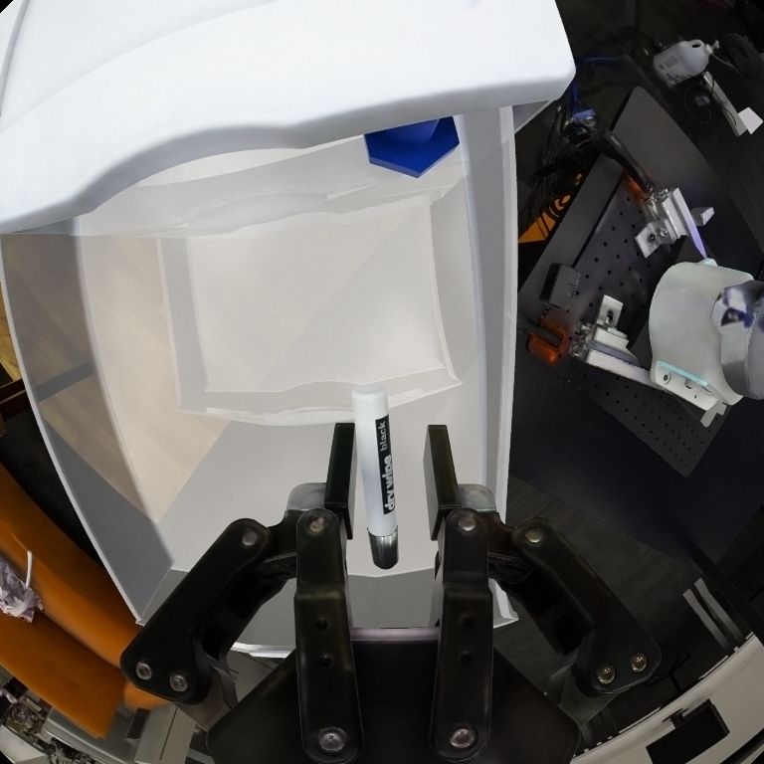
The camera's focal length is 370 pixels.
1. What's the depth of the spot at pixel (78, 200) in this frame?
3 inches
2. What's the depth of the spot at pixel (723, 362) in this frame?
10 inches
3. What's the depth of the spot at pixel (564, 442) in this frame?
18 inches
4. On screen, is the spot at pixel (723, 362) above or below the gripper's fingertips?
above
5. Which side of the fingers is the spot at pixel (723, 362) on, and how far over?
13 inches to the right
